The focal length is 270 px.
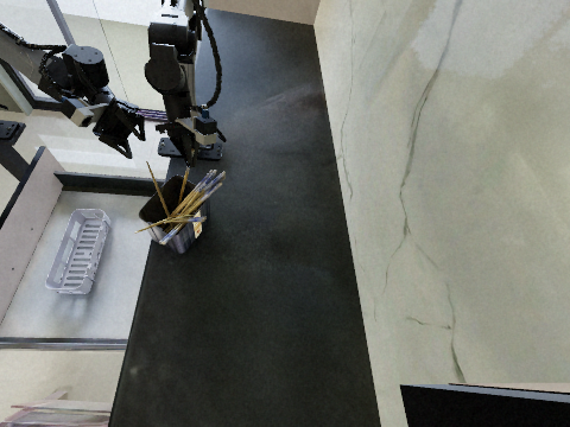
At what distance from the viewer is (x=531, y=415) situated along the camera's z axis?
6.5cm

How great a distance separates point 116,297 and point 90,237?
0.23m

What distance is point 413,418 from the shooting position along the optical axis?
0.10 metres

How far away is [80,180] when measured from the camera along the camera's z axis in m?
0.89

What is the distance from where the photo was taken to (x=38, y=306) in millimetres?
716

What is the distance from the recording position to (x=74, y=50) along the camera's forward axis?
1.663ft

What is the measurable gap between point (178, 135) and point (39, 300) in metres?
0.68

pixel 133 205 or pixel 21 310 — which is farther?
pixel 133 205

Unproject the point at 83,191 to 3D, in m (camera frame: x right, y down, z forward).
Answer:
(-0.736, -0.081, 0.910)

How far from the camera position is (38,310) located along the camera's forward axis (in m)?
0.71

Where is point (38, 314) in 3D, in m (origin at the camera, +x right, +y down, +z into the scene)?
(-0.709, 0.289, 0.707)

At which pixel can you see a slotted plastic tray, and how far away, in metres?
(86, 284), 0.727 metres

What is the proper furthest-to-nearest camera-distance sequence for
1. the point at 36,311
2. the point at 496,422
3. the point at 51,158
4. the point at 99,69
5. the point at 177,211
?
the point at 51,158 > the point at 36,311 > the point at 177,211 > the point at 99,69 > the point at 496,422

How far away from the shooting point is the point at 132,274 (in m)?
0.81

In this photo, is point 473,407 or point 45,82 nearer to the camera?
point 473,407

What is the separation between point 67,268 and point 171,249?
0.40 m

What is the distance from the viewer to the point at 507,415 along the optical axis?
7.0 cm

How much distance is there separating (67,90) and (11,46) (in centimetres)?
11.0
